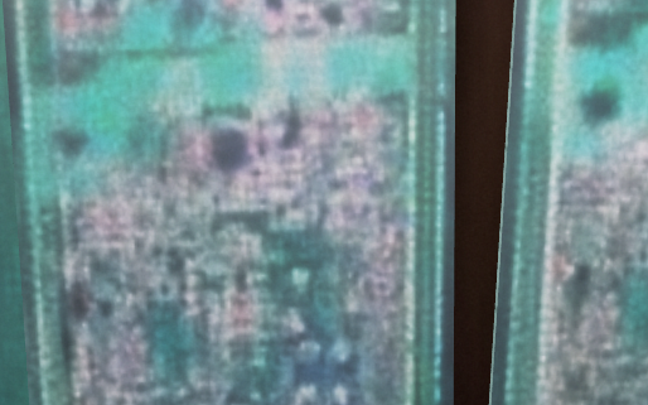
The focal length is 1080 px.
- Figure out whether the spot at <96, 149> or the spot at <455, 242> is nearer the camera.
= spot at <96, 149>
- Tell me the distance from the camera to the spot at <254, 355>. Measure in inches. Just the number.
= 6.3
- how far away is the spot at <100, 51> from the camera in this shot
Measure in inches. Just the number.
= 5.9
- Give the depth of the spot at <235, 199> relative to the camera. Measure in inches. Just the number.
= 6.1
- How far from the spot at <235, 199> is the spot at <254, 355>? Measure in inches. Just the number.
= 0.9
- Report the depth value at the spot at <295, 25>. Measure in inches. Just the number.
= 5.9
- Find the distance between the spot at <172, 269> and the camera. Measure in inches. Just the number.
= 6.1
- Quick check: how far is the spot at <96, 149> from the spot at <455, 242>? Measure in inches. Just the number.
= 2.4
